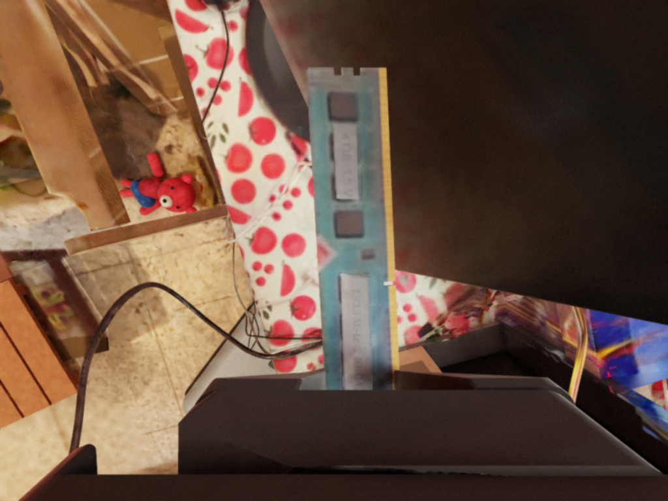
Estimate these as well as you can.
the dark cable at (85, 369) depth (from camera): 40 centimeters
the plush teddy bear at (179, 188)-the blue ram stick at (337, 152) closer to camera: the blue ram stick
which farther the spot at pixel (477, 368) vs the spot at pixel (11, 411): the spot at pixel (11, 411)
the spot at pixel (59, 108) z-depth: 50 centimeters
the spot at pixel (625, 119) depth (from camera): 9 centimeters
